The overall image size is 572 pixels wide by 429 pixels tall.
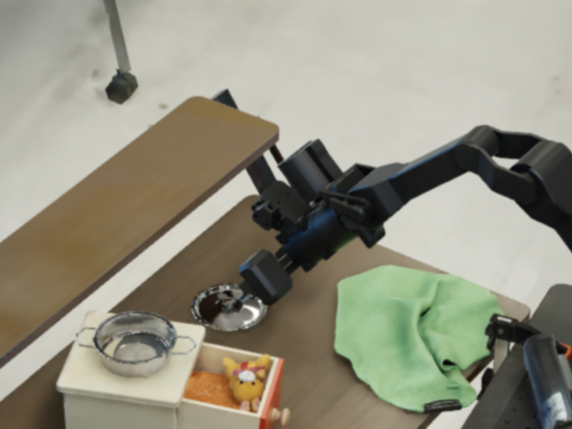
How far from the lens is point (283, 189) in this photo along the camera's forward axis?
318.4 cm

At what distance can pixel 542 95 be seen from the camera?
498.1 cm

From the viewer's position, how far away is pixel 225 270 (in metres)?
3.37

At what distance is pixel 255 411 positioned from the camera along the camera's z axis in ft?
9.92

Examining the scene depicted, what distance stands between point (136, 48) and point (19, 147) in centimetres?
40.6

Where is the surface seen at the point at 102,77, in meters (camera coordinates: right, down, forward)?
(-0.362, -0.270, 5.022)

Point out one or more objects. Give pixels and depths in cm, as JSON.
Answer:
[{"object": "silver metal pot", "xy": [151, 336], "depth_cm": 307.2}, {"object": "black rounded cylinder", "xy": [551, 403], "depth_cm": 301.6}, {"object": "green cloth", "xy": [435, 325], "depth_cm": 326.3}, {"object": "metal pot lid", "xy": [224, 309], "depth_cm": 329.3}]

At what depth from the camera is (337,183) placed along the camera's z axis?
10.132 feet

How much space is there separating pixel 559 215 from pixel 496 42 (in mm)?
2280

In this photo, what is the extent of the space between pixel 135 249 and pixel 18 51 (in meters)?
1.98

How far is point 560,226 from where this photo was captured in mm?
2901

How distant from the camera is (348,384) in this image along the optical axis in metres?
3.18

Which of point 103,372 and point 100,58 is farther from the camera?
point 100,58

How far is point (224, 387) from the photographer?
10.080ft

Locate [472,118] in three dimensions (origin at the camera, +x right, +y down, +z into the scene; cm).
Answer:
(35.9, -18.5, 491.6)

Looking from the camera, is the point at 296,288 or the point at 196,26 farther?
the point at 196,26

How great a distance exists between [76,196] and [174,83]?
5.715 ft

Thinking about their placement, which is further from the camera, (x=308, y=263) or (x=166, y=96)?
(x=166, y=96)
